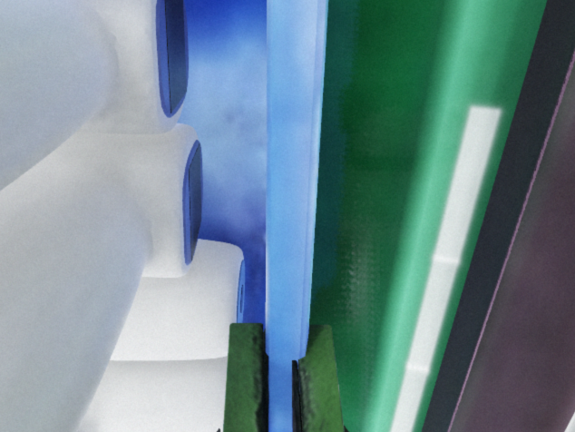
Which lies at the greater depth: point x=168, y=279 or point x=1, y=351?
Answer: point x=168, y=279
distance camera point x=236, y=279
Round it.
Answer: approx. 13 centimetres
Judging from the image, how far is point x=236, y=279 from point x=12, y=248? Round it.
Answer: approx. 8 centimetres
